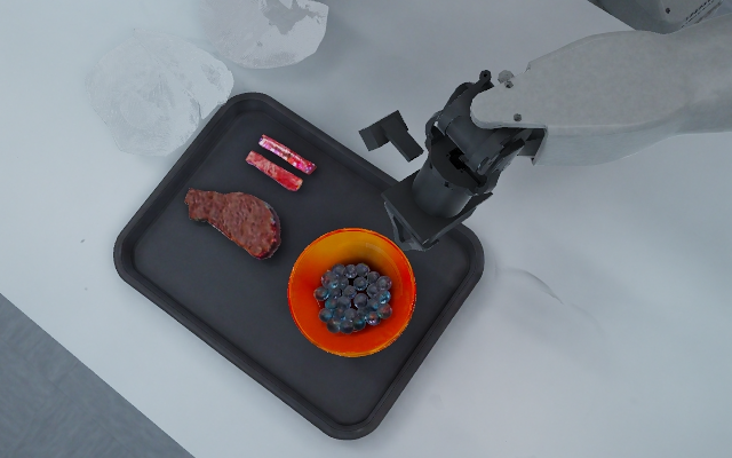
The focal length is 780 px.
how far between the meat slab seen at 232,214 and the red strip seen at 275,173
7.8 cm
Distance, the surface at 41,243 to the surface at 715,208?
89.3 cm
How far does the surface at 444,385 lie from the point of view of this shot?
98.3 cm
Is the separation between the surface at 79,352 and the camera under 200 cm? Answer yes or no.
yes
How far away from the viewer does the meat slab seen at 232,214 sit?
103.3 cm
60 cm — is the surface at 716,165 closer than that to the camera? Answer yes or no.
no
